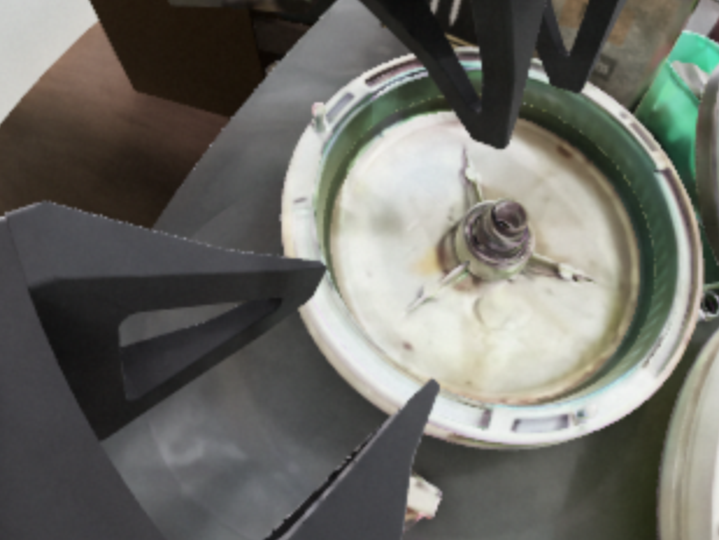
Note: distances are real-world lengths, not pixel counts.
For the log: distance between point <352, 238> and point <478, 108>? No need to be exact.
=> about 10 cm
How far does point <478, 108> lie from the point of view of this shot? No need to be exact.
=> about 12 cm
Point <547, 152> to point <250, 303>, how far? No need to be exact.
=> about 20 cm
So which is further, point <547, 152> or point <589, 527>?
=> point <547, 152>
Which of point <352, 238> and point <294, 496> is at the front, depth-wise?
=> point <294, 496>
